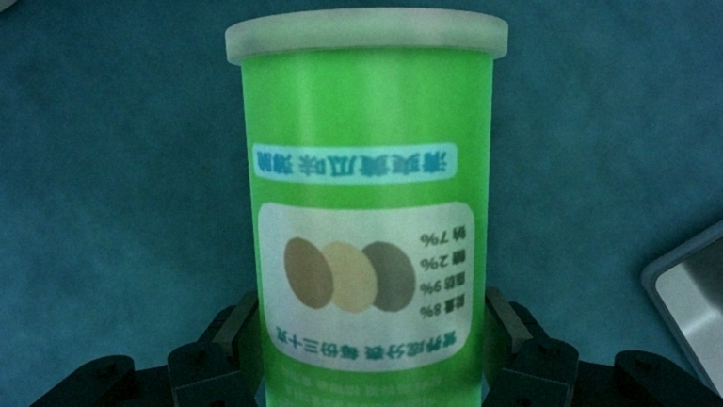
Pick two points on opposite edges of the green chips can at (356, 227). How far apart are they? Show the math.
Physical size ~ 5.7 cm
Opposite edges: (253, 227), (486, 227)
Size in the image = 486 - 253 = 233 px
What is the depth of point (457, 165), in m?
0.104
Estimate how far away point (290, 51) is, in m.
0.095
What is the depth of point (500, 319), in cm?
12.3
